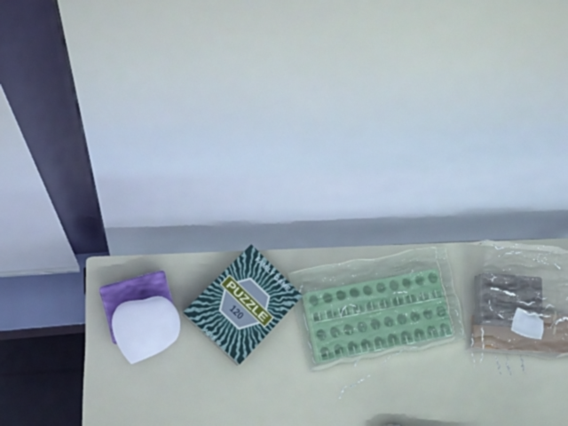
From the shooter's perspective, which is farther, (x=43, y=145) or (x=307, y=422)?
(x=307, y=422)

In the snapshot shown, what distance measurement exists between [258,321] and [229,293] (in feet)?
0.240

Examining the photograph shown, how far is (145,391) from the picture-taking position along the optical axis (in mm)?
1445

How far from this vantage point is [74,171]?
4.253 feet

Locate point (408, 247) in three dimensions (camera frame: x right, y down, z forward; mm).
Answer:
(243, 67, 1591)

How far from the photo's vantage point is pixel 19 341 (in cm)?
214.0

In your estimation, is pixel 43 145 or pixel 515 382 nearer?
pixel 43 145

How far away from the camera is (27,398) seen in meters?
2.111

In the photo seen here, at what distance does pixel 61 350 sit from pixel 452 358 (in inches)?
42.89

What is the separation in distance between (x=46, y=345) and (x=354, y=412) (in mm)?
996

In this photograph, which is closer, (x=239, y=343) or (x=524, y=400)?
(x=239, y=343)

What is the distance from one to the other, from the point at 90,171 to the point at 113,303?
0.248 m

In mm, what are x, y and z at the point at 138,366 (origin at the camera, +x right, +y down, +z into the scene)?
(-258, 272, 1454)

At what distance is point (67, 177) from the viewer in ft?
4.347

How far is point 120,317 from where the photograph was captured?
1396 mm

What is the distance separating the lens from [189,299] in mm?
1496

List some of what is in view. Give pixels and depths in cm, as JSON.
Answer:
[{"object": "green patterned pack", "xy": [383, 318], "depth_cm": 150.6}]

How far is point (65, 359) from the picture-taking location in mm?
2148
